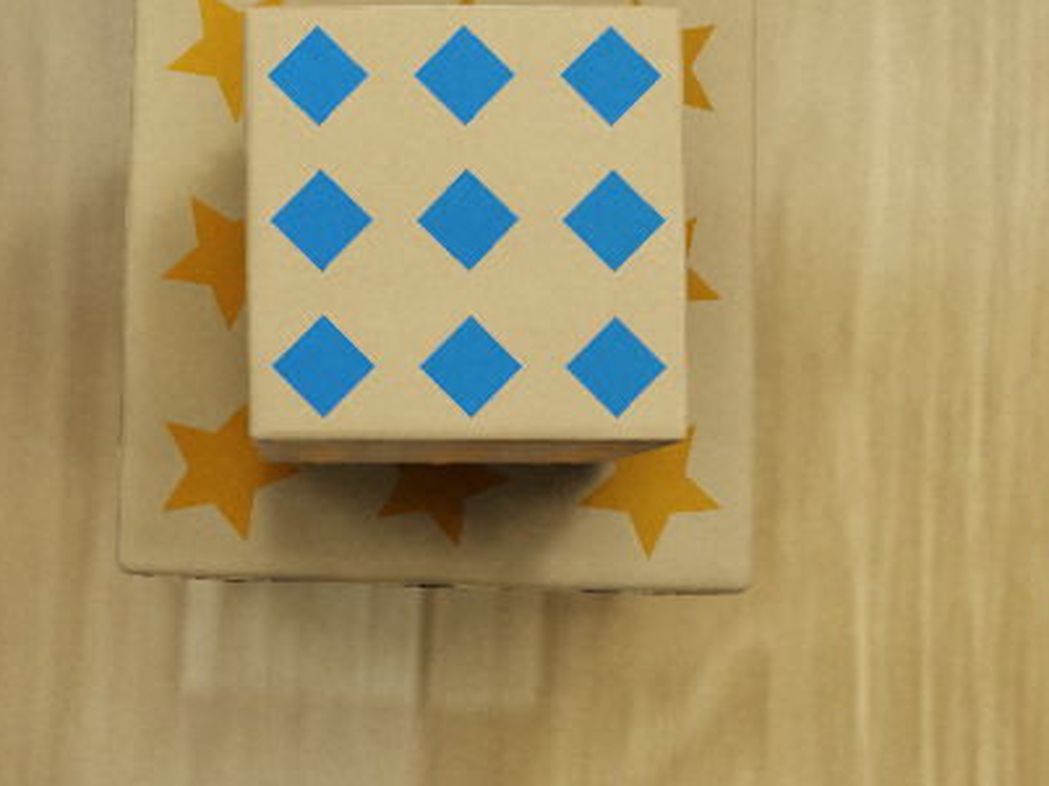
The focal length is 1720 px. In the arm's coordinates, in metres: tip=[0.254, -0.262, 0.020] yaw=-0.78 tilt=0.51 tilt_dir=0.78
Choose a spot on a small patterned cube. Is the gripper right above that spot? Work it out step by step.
Small patterned cube: at (379, 178)
Going straight down, the gripper lands at: (433, 507)
Gap right in the image: about -0.006 m
Gap up in the image: about 0.022 m
Image right, in the arm's axes = (cos(yaw), sin(yaw)) = (cos(-0.78), sin(-0.78)) = (0.711, -0.703)
Image up, in the arm's axes = (-sin(yaw), cos(yaw)) = (0.703, 0.711)
Move = gap right * image right + gap up * image up = -0.006 * (0.711, -0.703) + 0.022 * (0.703, 0.711) = (0.011, 0.020) m
Target = tip + move = (0.254, -0.262) + (0.011, 0.020) = (0.265, -0.242) m
Distance to move = sqrt(0.011^2 + 0.020^2) = 0.023 m
Lined up (within 0.02 m)? 0.023 >= 0.02, so no
